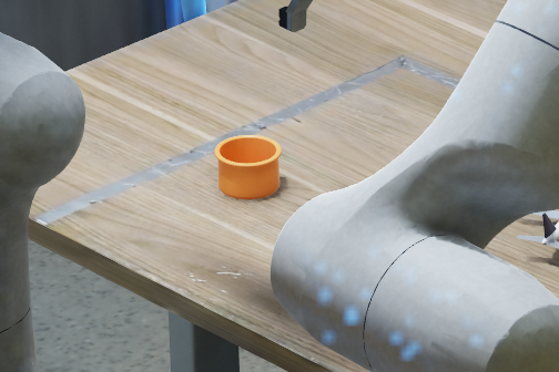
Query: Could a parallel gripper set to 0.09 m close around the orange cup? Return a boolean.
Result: True
